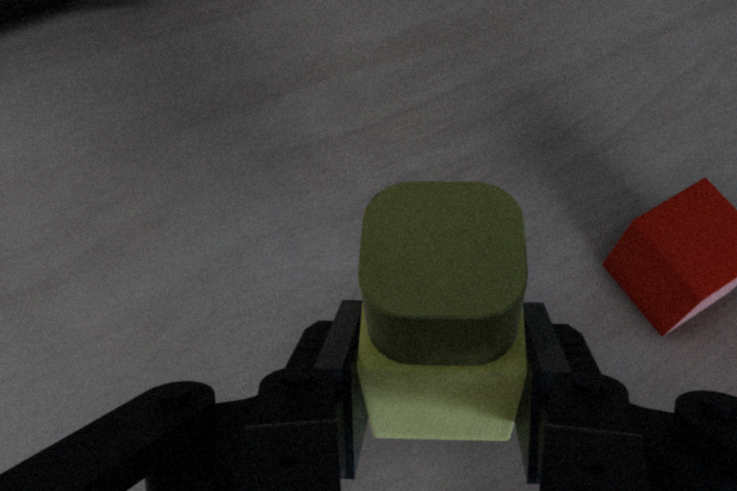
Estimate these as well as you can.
Question: The yellow-green hollow block — how wide is it in reality?
Answer: Around 1.1 inches

Question: Let me know the depth of the yellow-green hollow block.
Answer: Around 4.5 inches

Question: Ignore everything else; how wide is the red cube?
Answer: Around 1.6 inches

Question: Depth to the red cube, please.
Answer: Around 8.1 inches

Question: how far is the red cube seen at (697, 224) from the yellow-green hollow block seen at (455, 275) in real life
Answer: Around 4.7 inches

